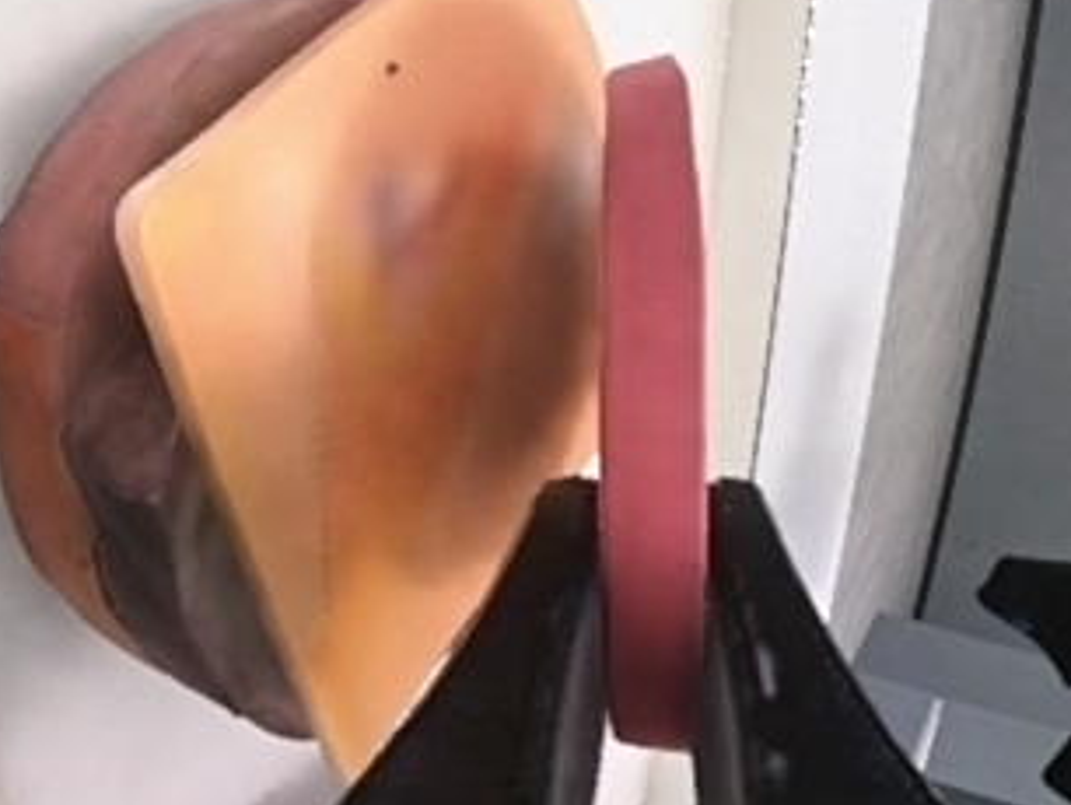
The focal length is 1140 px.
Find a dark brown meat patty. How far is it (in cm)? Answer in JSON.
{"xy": [138, 509], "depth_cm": 9.9}
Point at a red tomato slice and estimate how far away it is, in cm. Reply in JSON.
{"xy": [642, 572], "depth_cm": 9.1}
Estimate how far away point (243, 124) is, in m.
0.097
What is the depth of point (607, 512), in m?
0.090
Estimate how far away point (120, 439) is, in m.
0.099
